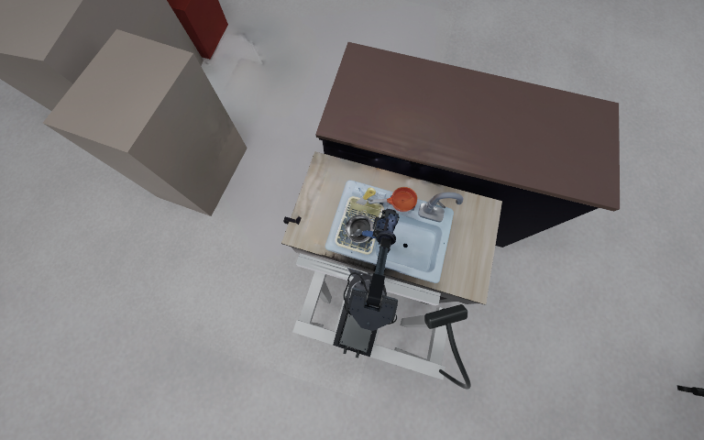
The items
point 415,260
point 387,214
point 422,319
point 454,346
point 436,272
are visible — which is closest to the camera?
point 454,346

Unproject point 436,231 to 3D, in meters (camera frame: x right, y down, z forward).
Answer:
(0.304, 0.041, 1.061)

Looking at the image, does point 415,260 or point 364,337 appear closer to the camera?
point 364,337

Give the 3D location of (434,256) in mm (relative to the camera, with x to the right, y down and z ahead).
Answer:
(286, 126, 1031)

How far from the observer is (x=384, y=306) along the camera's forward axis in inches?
24.57

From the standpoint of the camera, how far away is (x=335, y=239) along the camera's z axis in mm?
1001

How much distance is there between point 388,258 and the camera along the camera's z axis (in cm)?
105.0

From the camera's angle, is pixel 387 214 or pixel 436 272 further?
pixel 436 272

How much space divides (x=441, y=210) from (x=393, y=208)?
0.167 meters

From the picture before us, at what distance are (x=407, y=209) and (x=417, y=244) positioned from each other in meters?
0.134

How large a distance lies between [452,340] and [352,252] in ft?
1.458

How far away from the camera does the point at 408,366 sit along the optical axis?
0.937 metres

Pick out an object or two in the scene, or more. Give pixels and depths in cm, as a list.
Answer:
- yellow dish rack [378,208]: 105.5 cm

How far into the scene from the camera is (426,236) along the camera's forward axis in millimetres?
1078

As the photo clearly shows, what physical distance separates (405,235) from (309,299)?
41.3 centimetres

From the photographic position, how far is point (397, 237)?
1.073m

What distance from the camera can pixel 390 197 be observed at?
1.059 metres

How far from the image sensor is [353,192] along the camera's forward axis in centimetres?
105.3
